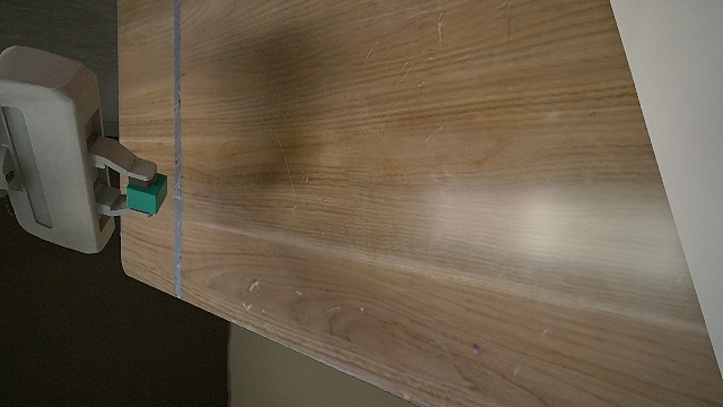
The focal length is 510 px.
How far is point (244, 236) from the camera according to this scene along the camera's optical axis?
0.59m

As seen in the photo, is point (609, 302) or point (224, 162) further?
point (224, 162)

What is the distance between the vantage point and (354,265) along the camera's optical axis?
18.23 inches

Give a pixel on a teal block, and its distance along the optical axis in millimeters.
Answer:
(158, 196), 426 millimeters

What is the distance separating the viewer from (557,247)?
1.075 ft

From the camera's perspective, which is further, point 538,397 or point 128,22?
point 128,22

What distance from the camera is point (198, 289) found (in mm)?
679

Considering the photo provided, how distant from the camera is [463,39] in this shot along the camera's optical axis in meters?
0.37

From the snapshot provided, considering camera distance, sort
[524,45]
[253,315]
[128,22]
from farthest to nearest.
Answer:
[128,22]
[253,315]
[524,45]

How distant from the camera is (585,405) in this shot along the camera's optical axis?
0.32m

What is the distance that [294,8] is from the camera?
50.9 centimetres

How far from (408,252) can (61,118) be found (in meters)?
0.28

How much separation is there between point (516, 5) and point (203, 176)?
1.473 ft

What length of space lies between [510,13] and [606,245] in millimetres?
164

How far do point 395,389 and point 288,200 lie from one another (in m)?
0.21

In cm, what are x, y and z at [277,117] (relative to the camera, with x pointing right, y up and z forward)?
(-8.8, 9.1, 53.7)

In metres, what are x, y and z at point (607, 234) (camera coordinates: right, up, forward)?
(0.146, -0.019, 0.305)

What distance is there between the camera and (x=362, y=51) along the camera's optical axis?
1.458 feet
